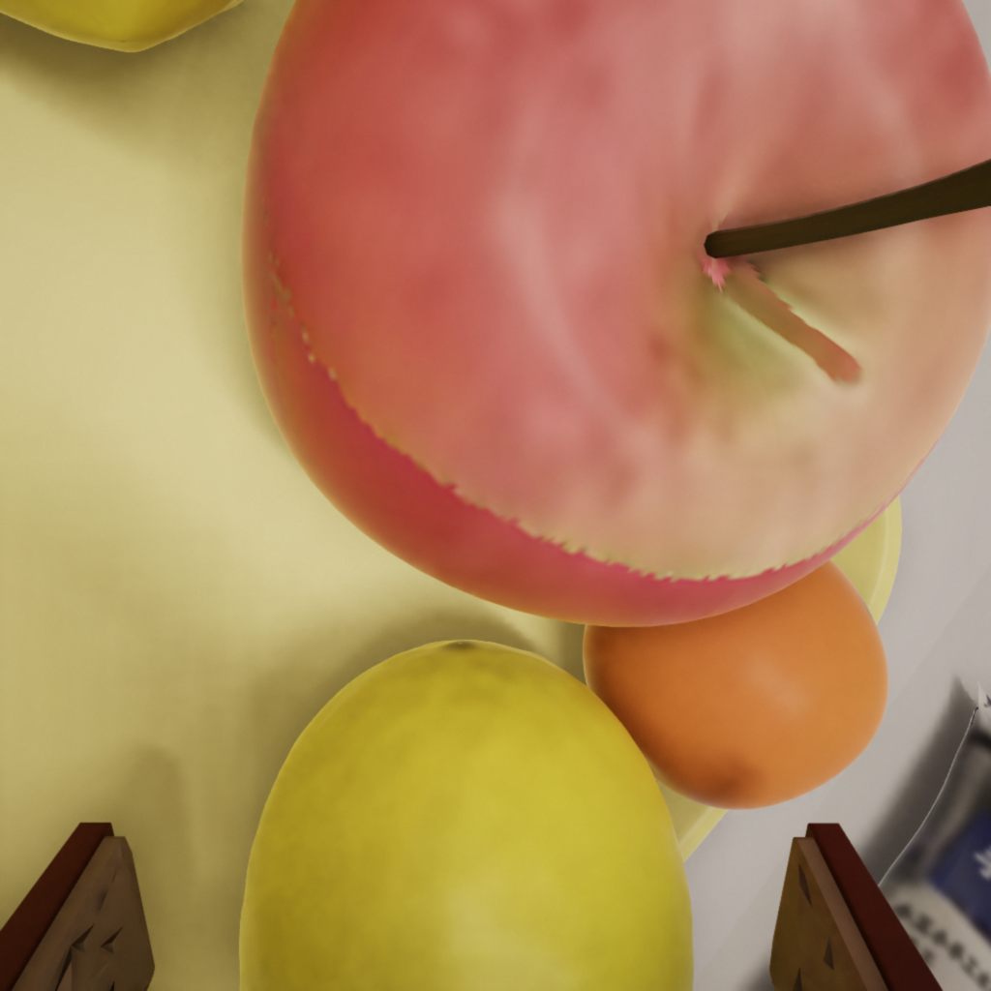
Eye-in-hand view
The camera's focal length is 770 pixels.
Q1. Would you need to slide right to line up with pixel (830, 746)? Answer in JSON.
A1. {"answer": true}

Q2. need to line up on pixel (157, 57), how much each way
Give it in m. Answer in JSON. Count right and down as positive.
A2. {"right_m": -0.041, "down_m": -0.096}

Q3. What's the spacing between the jaw tips and pixel (141, 205)? Give it in m. Answer in JSON.
A3. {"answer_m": 0.100}

